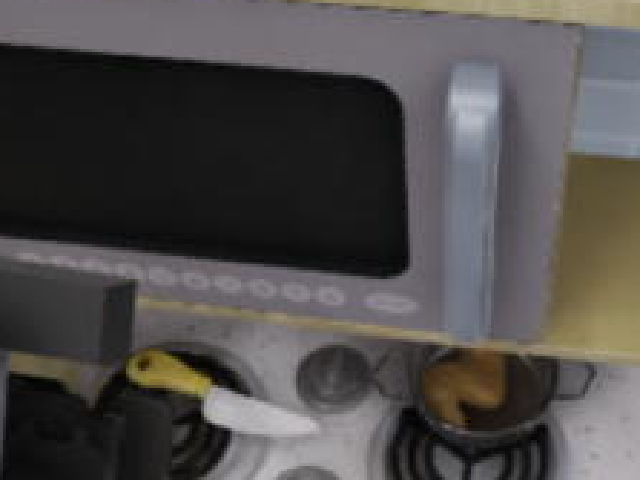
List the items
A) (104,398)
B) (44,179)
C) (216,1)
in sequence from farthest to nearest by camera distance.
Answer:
(104,398) > (44,179) > (216,1)

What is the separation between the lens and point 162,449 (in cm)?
43.3

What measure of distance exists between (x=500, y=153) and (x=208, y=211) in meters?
0.14

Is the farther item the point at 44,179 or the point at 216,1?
the point at 44,179

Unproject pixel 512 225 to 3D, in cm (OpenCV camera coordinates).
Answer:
(7.8, -0.6, 48.4)

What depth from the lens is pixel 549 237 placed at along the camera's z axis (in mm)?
486

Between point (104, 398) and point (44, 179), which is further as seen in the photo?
point (104, 398)

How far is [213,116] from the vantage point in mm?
479

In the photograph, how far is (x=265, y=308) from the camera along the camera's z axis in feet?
1.88

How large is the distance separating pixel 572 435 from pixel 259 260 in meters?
0.33

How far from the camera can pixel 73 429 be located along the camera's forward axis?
0.42 m

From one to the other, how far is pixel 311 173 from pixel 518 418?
1.113 feet

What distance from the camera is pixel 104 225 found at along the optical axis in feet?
1.82

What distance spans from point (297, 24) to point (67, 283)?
0.12 meters

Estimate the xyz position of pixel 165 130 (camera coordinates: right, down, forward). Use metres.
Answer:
(-0.062, -0.044, 0.492)

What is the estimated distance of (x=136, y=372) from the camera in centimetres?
80.6

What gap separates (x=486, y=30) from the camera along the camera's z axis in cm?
40.5
